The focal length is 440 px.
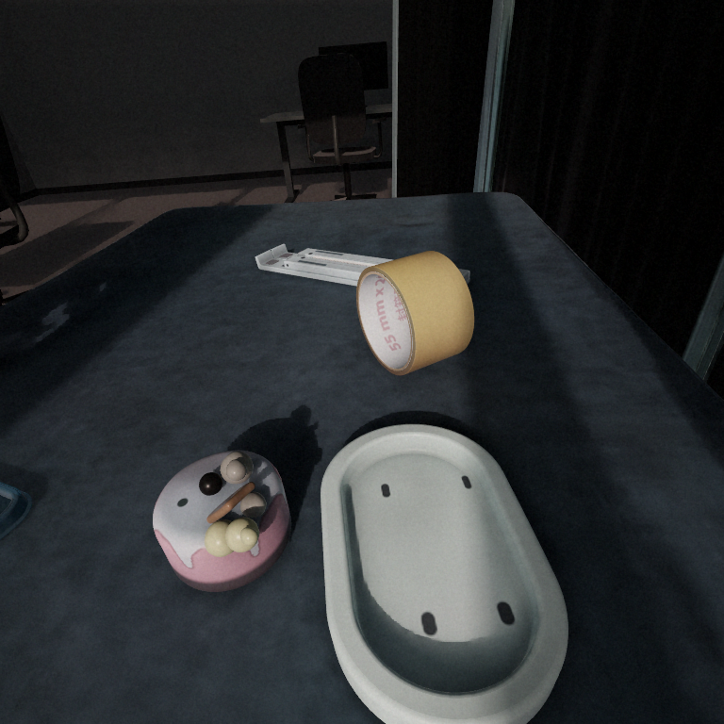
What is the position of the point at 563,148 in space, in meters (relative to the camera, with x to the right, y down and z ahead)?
(0.329, -0.349, 0.727)

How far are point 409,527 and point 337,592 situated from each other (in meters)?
0.055

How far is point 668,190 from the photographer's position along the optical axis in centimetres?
58.2

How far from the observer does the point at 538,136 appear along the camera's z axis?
77.1cm

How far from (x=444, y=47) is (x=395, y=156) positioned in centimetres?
36.4

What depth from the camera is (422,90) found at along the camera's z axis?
1.099m

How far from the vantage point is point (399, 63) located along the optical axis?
1.185 m

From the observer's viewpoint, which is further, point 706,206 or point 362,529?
point 706,206

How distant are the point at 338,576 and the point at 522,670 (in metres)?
0.080

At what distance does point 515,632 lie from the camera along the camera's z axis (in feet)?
0.614

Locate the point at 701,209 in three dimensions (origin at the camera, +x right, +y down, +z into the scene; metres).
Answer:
(0.421, -0.188, 0.550)

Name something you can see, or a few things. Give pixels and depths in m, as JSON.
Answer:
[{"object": "yellow tape roll", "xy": [403, 329], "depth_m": 0.399}, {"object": "white folded stand", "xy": [311, 267], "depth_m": 0.548}, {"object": "white oval tray", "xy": [459, 543], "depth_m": 0.224}]

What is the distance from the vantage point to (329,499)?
23.7cm

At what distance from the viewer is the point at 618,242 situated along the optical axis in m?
0.672

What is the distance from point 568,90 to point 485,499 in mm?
716

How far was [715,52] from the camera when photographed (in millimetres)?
496

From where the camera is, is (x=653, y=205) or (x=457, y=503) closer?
(x=457, y=503)

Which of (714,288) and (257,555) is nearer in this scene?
(257,555)
